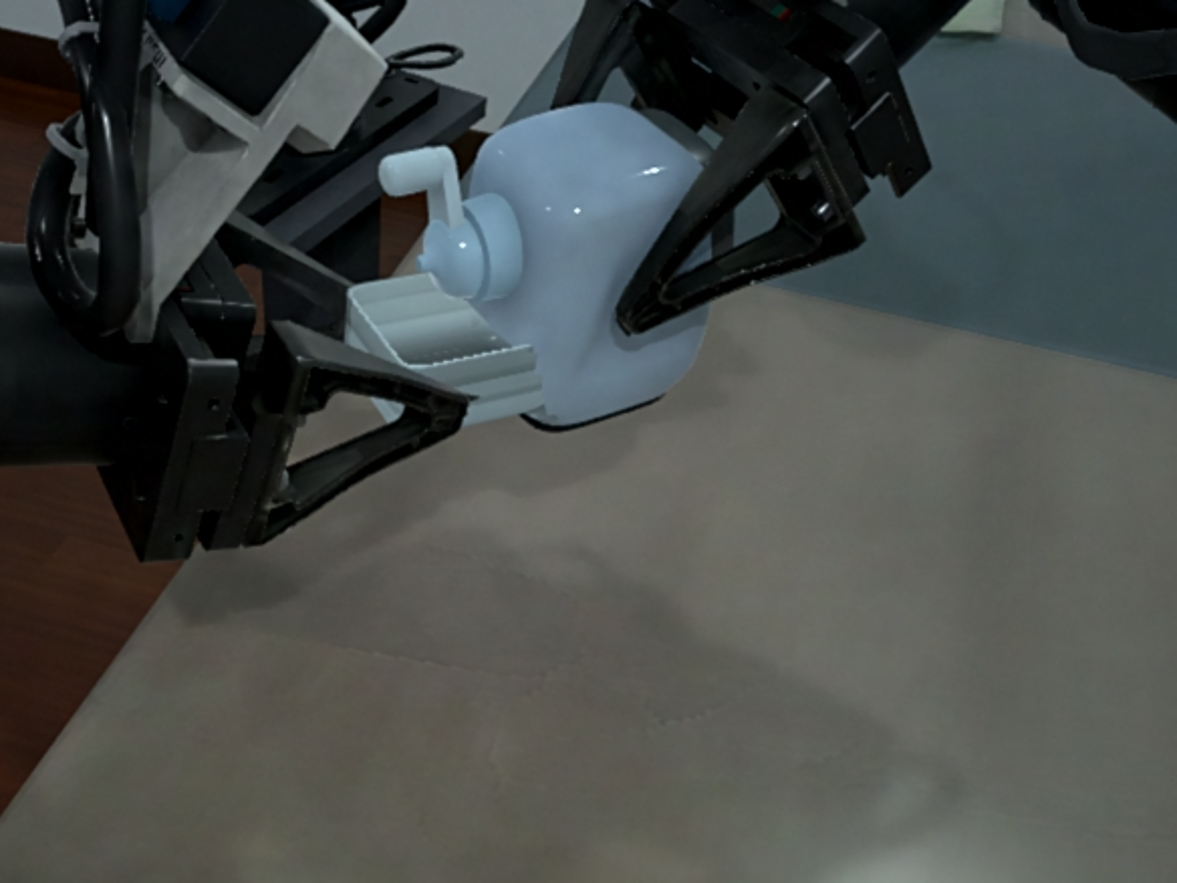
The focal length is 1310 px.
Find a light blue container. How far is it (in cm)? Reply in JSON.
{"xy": [527, 218], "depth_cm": 37.6}
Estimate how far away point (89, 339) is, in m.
0.32
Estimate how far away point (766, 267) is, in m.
0.40
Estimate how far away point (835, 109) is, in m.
0.36
